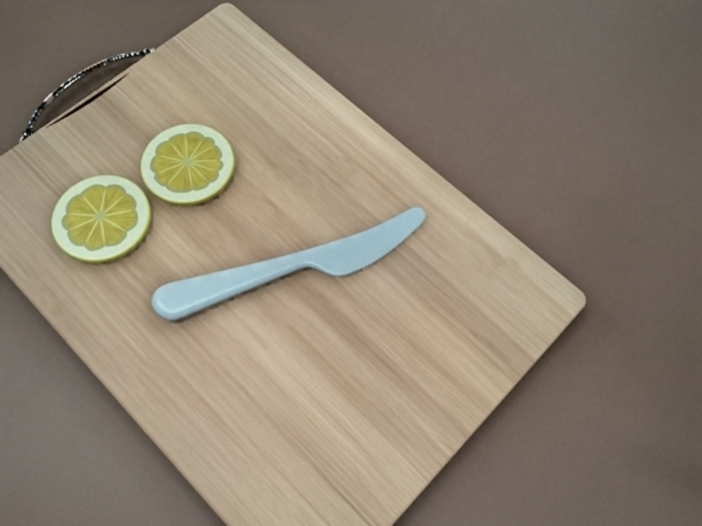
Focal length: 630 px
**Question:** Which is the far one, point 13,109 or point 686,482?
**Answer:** point 13,109

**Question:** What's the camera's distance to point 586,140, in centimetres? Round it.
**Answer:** 45 centimeters

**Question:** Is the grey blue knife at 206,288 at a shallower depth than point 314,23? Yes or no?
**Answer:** yes

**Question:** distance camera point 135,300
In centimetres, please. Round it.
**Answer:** 37 centimeters

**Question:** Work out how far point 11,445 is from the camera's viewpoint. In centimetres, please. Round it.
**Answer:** 36 centimeters

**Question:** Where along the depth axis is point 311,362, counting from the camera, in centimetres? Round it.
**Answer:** 36 centimeters

